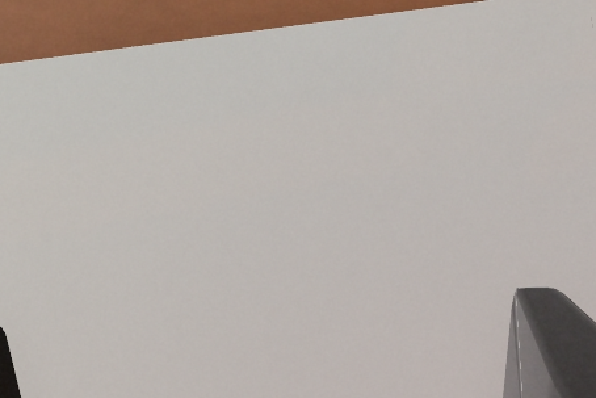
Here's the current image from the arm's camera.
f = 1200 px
Operator: Sideways distance, fingertips to the surface at column 360, row 68? Use cm. Count right as positive.
Robot: 0.6
Operator: Is the fingertip distance to the surface at column 292, row 288 shorter than 4 centimetres?
Robot: no
Operator: Along the gripper's pointing direction, would the surface at column 360, row 68 lie beyond a 21 centimetres advance?
Robot: no
